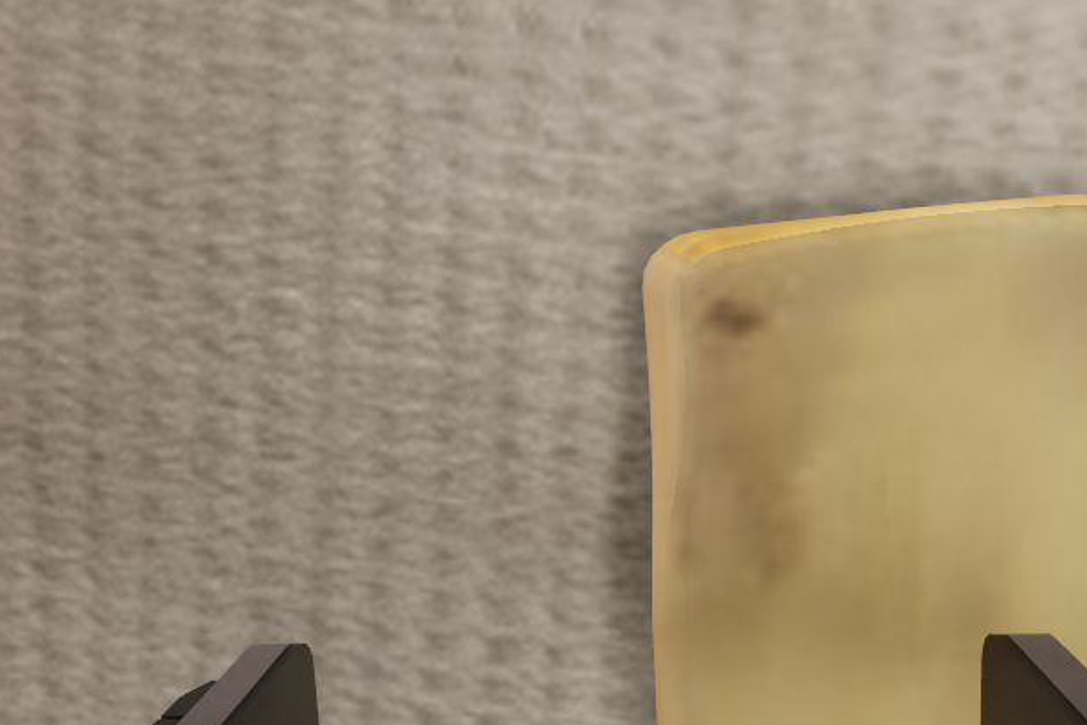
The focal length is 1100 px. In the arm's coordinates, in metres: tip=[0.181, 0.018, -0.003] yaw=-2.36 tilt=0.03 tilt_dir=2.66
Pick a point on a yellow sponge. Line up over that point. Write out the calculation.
Yellow sponge: at (810, 441)
Spot straight below the gripper: (634, 562)
Error right in the image ≈ 0.026 m
Error up in the image ≈ 0.029 m
Image right, in the arm's axes = (cos(yaw), sin(yaw)) = (cos(-2.36), sin(-2.36)) = (-0.710, -0.704)
Image up, in the arm's axes = (-sin(yaw), cos(yaw)) = (0.704, -0.710)
Move = error right × image right + error up × image up = 0.026 × (-0.710, -0.704) + 0.029 × (0.704, -0.710) = (0.002, -0.039) m
New position = tip + move = (0.181, 0.018) + (0.002, -0.039) = (0.183, -0.021) m
Distance to move = √(0.002² + (-0.039)²) = 0.039 m
Already lined up (within 0.02 m)? 0.039 ≥ 0.02, so no
